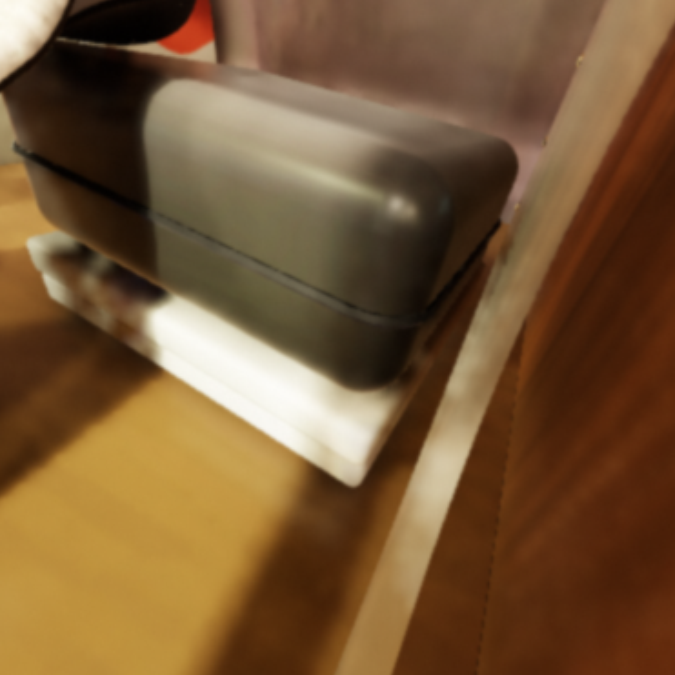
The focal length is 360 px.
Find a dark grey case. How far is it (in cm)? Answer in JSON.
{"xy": [199, 175], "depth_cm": 5.6}
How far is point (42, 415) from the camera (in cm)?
7.5
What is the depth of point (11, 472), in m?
0.065
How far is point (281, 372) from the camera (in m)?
0.070
